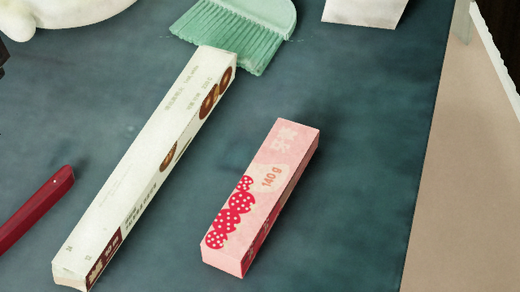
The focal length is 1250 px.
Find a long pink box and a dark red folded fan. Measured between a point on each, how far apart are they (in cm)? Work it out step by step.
Long pink box: at (292, 149), depth ~ 131.9 cm
Dark red folded fan: at (36, 208), depth ~ 130.2 cm
Gap in the image plane ~ 27.3 cm
Depth gap = 131.9 - 130.2 = 1.7 cm
Distance = sqrt(gap in the image plane**2 + depth gap**2) = sqrt(27.3**2 + 1.7**2) = 27.4 cm
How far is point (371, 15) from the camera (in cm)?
144.7
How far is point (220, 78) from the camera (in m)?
1.377
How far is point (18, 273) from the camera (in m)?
1.279
